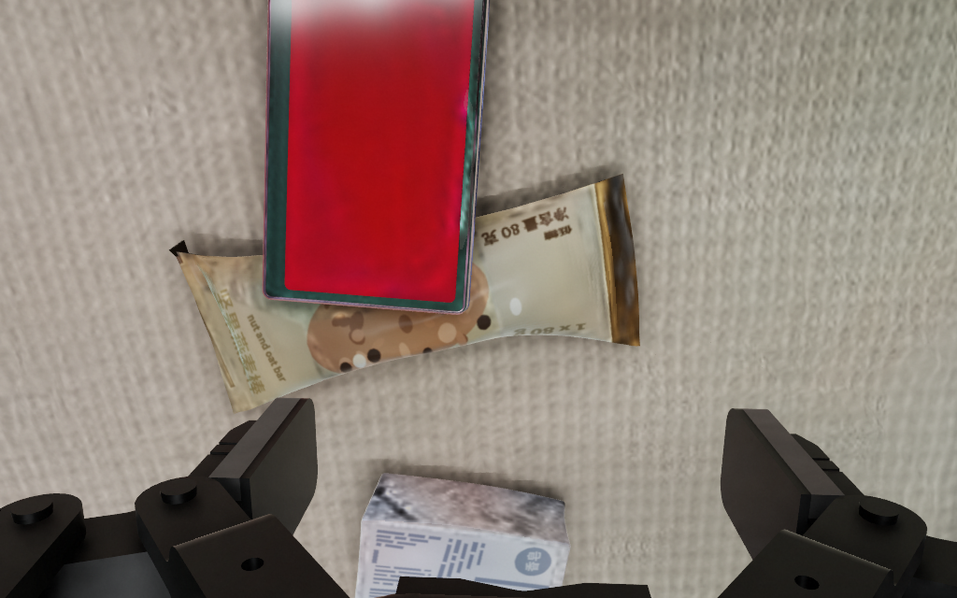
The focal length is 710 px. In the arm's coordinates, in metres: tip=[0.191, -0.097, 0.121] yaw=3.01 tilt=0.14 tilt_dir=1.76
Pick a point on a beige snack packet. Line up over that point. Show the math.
Beige snack packet: pixel (586, 232)
Spot straight below the gripper: (500, 248)
Error right in the image ≈ 0.035 m
Error up in the image ≈ 0.005 m
Image right, in the arm's axes = (cos(yaw), sin(yaw)) = (cos(3.01), sin(3.01)) = (-0.991, 0.131)
Image up, in the arm's axes = (-sin(yaw), cos(yaw)) = (-0.131, -0.991)
Move = error right × image right + error up × image up = 0.035 × (-0.991, 0.131) + 0.005 × (-0.131, -0.991) = (-0.035, 0.000) m
New position = tip + move = (0.191, -0.097) + (-0.035, 0.000) = (0.156, -0.097) m
Distance to move = √((-0.035)² + 0.000²) = 0.035 m
Lined up before the move (within 0.02 m)? 0.035 ≥ 0.02, so no
